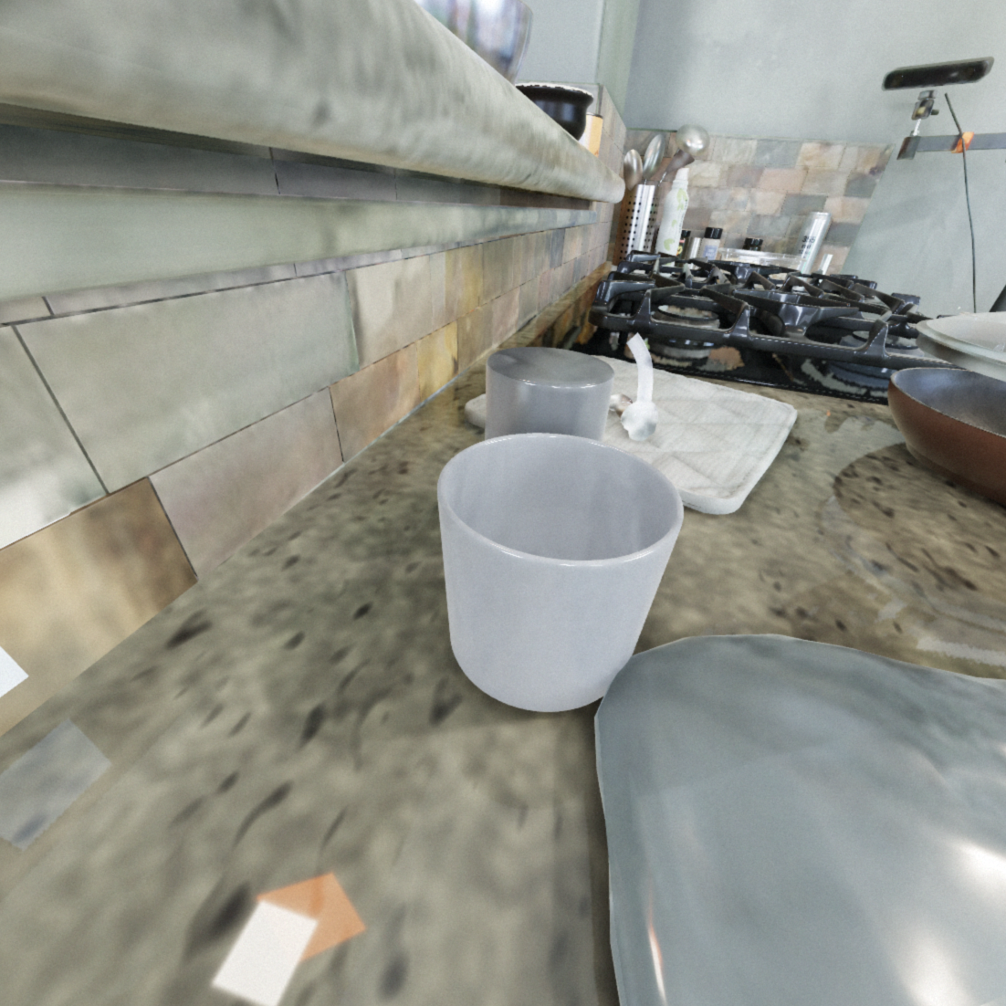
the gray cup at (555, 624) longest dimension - 9 centimeters.
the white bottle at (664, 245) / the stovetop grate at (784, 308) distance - 69 centimeters.
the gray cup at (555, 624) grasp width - 6 centimeters.
